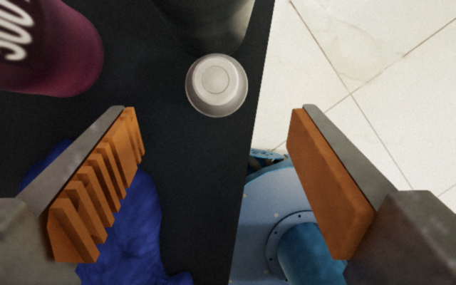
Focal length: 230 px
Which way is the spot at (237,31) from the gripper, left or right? Right
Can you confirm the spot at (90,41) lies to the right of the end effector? No
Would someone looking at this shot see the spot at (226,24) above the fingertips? Yes
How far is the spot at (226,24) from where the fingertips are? 7 cm
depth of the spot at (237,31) 13 cm
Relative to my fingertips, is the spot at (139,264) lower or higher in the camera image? Lower
